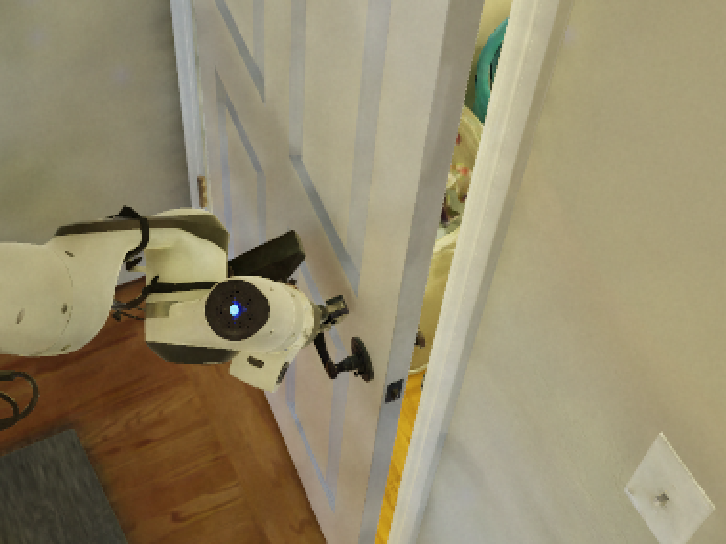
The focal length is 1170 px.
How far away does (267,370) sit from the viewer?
1432mm

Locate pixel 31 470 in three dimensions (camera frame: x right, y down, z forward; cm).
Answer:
(-69.2, 41.4, 244.6)

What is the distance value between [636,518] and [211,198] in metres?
1.467

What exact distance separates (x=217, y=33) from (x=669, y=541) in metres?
1.131

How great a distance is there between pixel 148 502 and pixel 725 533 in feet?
5.356

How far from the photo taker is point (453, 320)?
1384 mm

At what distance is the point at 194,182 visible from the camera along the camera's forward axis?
2.475m

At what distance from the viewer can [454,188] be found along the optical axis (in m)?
2.539

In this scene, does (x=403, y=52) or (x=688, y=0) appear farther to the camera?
(x=403, y=52)

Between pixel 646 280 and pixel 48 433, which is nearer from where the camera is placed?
pixel 646 280

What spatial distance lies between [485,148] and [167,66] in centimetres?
120.9

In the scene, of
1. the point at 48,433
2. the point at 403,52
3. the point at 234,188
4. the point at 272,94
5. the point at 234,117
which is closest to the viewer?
the point at 403,52

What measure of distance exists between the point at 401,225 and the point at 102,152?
3.916ft

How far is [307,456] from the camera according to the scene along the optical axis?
229.4 centimetres

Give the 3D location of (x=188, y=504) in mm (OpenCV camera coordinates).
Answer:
(-362, 483, 2434)

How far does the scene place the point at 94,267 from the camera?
118.0 centimetres

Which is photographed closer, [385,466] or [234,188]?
[385,466]

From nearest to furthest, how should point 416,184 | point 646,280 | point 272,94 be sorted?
point 646,280 → point 416,184 → point 272,94

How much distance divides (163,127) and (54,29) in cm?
38.6

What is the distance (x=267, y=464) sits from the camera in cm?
249.3

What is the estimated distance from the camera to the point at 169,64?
7.219 ft

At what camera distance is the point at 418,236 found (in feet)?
4.142

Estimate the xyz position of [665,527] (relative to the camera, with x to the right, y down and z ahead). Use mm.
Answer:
(282, 238, 1091)
